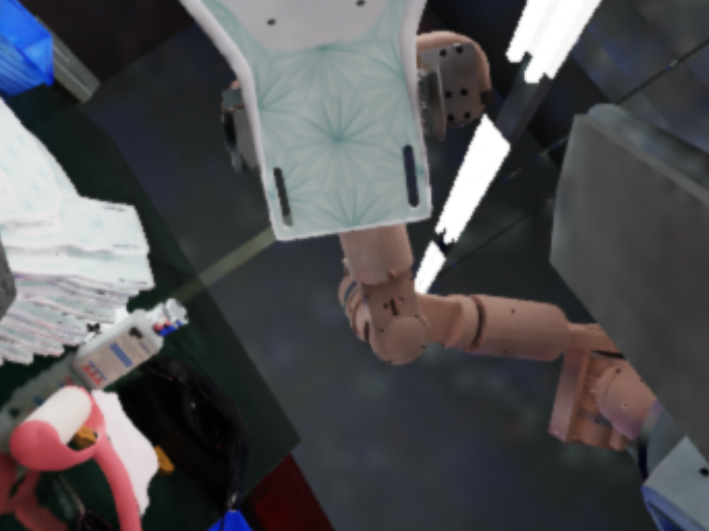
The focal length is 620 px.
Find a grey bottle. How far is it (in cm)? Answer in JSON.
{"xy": [123, 355], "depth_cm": 81.4}
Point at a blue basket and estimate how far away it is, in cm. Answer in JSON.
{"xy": [11, 59], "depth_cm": 118.9}
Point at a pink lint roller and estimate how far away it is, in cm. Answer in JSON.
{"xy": [42, 453], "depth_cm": 57.3}
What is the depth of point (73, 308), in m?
0.57
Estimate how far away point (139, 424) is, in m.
0.89
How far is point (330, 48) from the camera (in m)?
0.25
